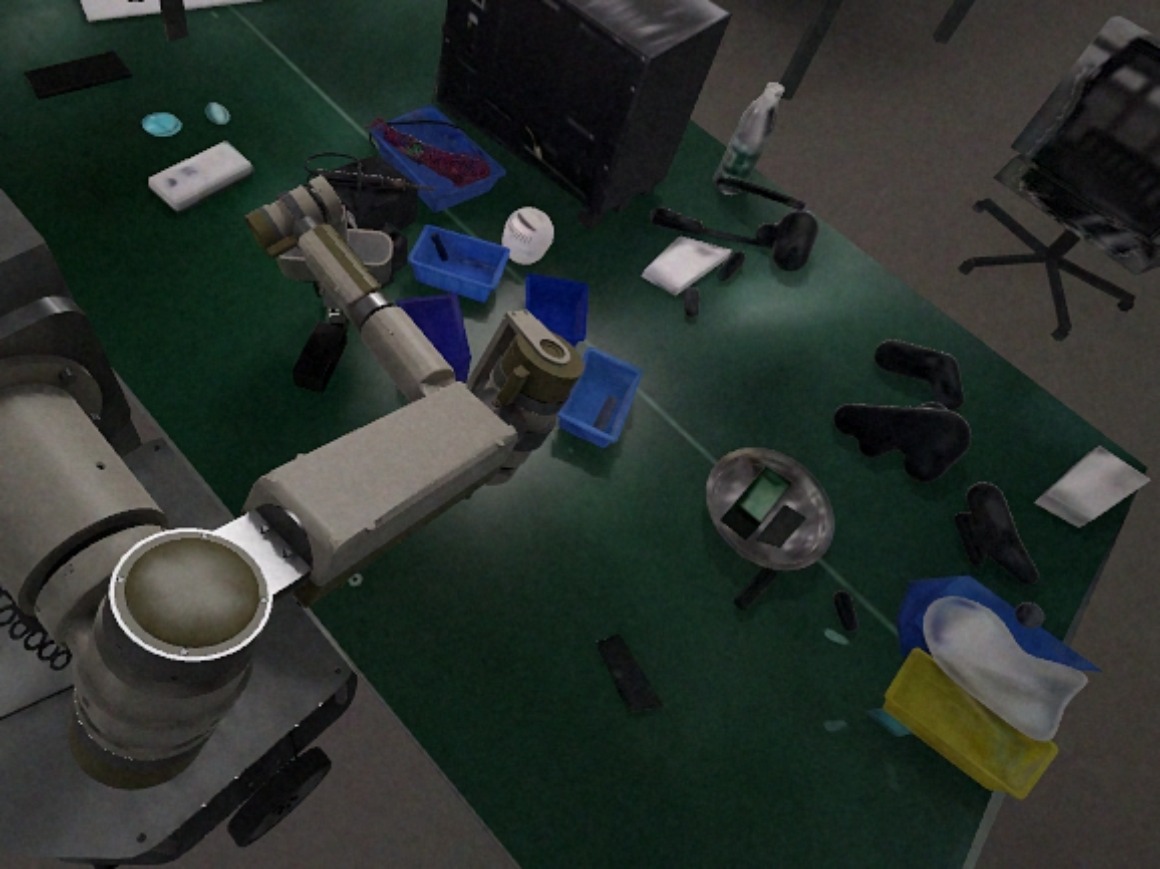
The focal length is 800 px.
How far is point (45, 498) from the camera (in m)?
0.47
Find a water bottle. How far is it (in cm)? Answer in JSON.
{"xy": [751, 129], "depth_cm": 141.4}
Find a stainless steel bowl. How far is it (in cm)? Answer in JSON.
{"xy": [815, 506], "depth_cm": 116.9}
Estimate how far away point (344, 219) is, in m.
0.95
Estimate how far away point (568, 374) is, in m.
0.67
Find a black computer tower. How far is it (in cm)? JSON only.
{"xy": [597, 57], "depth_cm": 119.8}
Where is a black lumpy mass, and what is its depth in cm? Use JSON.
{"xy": [938, 440], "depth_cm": 121.8}
